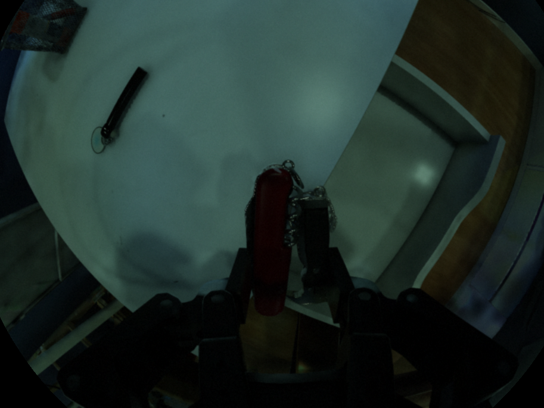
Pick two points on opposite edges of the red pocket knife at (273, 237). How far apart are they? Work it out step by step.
Real size: about 2.6 cm
Edge pixels: (245, 237), (298, 237)
Size in the image = 298 - 245 = 53 px
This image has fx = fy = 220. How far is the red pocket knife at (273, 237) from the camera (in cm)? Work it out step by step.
Distance = focal length * real size / size in the image = 220 * 2.6 / 53 = 10.8 cm
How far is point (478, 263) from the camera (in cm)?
80.3
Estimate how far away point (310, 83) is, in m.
0.130
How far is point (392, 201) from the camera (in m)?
0.273
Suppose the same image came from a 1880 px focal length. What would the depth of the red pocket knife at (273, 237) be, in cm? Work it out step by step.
Distance = focal length * real size / size in the image = 1880 * 2.6 / 53 = 92.2 cm
